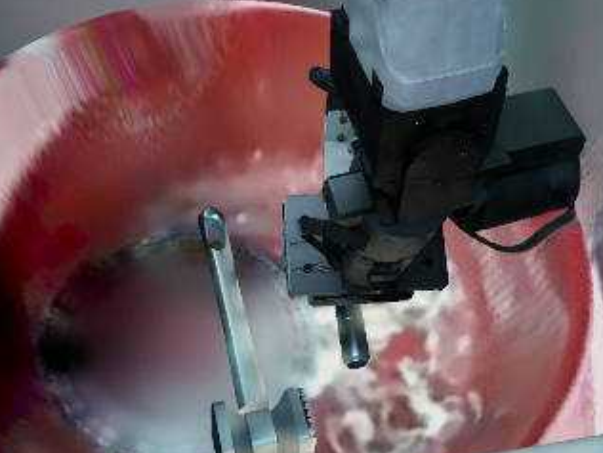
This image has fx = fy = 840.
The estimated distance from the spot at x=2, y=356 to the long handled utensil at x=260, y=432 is 17.8 cm.
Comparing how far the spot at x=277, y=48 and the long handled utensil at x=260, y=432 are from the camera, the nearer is the long handled utensil at x=260, y=432.
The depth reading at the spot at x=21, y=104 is 60.9 cm.
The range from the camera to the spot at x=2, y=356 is 58.9 cm.
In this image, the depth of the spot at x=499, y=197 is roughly 43.1 cm.
